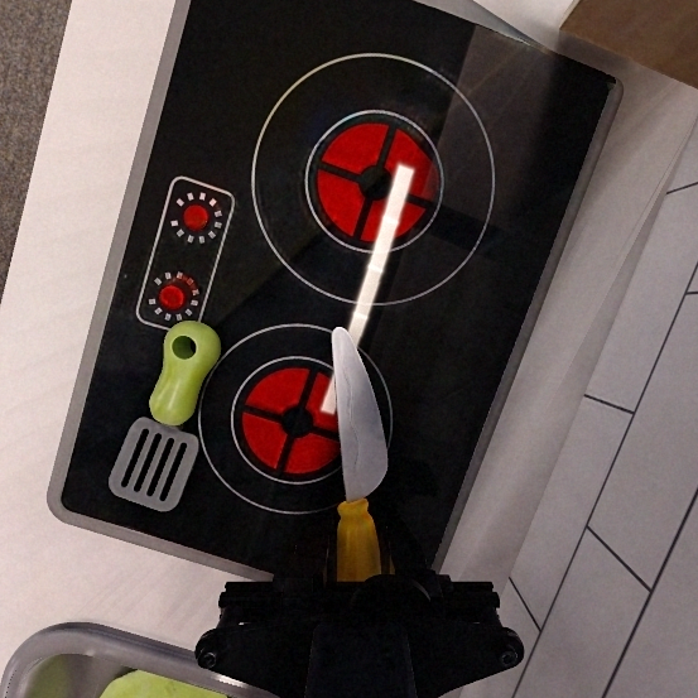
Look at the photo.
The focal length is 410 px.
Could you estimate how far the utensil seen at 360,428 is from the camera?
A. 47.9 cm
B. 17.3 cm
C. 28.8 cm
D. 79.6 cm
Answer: B. 17.3 cm
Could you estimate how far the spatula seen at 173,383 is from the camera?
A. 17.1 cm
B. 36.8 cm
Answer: A. 17.1 cm
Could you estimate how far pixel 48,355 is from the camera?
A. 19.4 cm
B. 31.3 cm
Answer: A. 19.4 cm
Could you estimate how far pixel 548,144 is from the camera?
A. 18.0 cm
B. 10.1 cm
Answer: A. 18.0 cm
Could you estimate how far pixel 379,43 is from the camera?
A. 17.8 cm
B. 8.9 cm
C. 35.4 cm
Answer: A. 17.8 cm
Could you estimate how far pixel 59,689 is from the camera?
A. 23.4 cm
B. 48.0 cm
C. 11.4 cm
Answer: A. 23.4 cm
